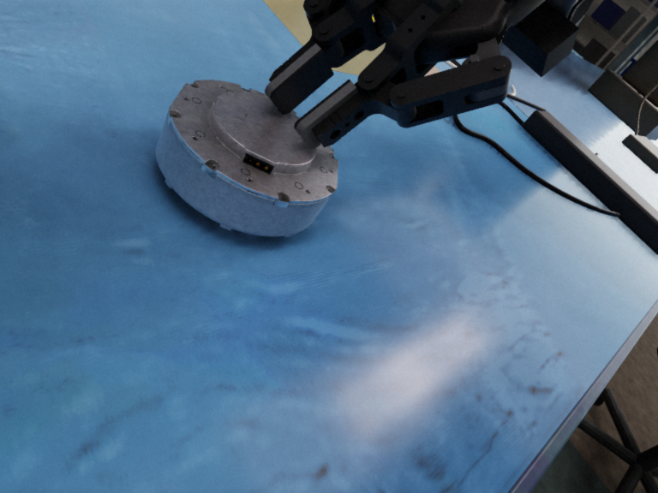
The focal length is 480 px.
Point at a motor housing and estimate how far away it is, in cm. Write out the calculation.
Position in the image: (255, 149)
Edges: (168, 108), (320, 211)
Span in pixels = sqrt((320 - 168)^2 + (211 - 108)^2) = 184 px
Physical span: about 8.9 cm
Distance from the camera = focal length * physical span / span in pixels = 480 * 8.9 / 184 = 23.2 cm
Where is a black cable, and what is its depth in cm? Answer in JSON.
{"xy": [531, 175], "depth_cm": 59.7}
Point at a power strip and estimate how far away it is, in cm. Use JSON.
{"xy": [627, 203], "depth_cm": 68.7}
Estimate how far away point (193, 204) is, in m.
0.232
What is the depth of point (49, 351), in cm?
16.4
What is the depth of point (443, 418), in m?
0.243
